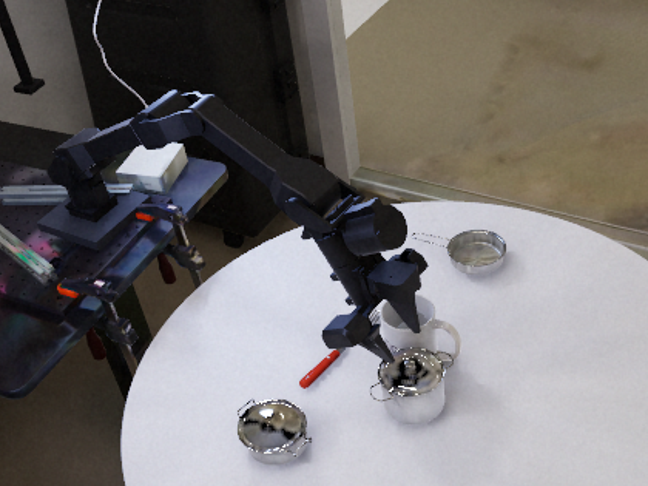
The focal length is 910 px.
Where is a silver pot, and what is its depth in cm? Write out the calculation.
Pixel: (409, 406)
Endpoints: (384, 407), (443, 398)
Apparent size = √((443 - 384)² + (407 - 398)²) = 60 px
Actual size ≈ 8.6 cm
Distance = focal length × actual size / apparent size = 910 × 8.6 / 60 = 130.4 cm
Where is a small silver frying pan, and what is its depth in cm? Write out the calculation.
Pixel: (482, 259)
Endpoints: (447, 252), (506, 252)
Apparent size = 506 - 447 = 59 px
Actual size ≈ 9.9 cm
Distance = focal length × actual size / apparent size = 910 × 9.9 / 59 = 152.7 cm
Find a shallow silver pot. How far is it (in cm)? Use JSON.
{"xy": [264, 459], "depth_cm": 128.2}
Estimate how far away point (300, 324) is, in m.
1.50
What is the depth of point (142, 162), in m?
1.64
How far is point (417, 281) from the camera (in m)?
1.19
